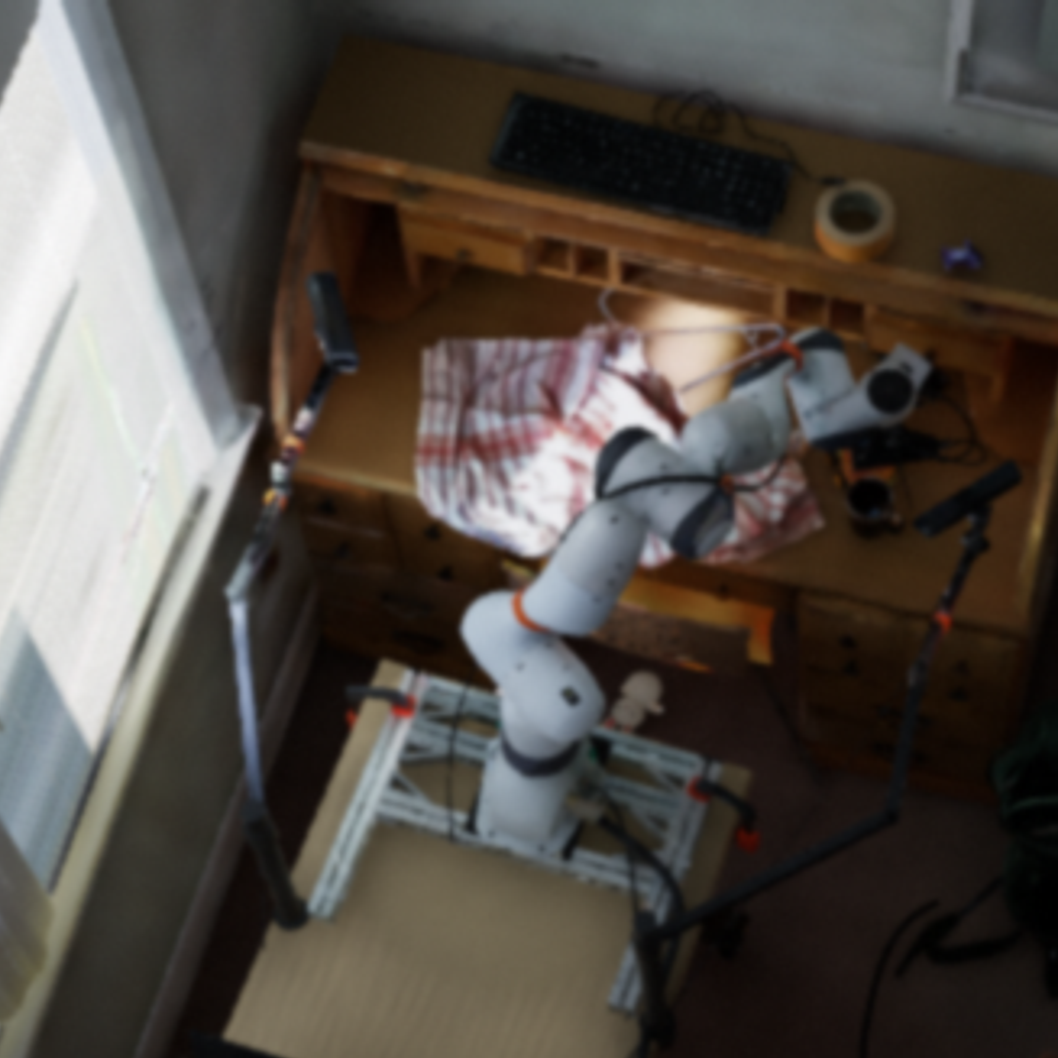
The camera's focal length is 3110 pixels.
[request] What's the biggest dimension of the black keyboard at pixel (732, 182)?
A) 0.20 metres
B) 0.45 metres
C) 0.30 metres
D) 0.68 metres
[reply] B
